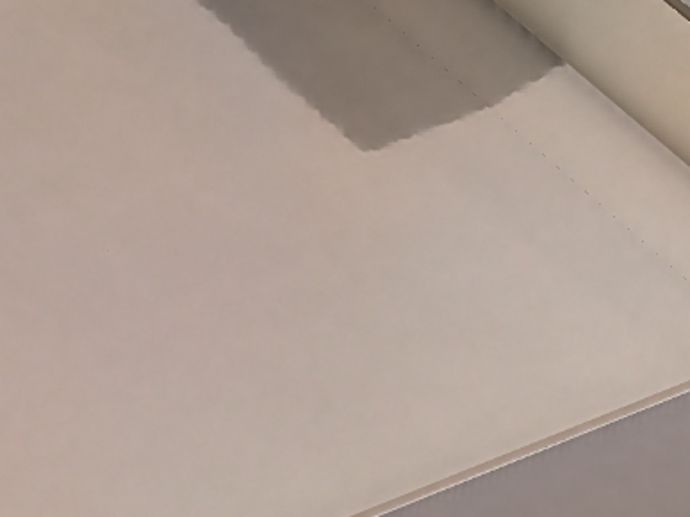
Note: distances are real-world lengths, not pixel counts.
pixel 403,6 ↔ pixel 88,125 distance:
6.1 cm
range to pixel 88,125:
82.0 cm
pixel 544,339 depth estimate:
77.4 cm
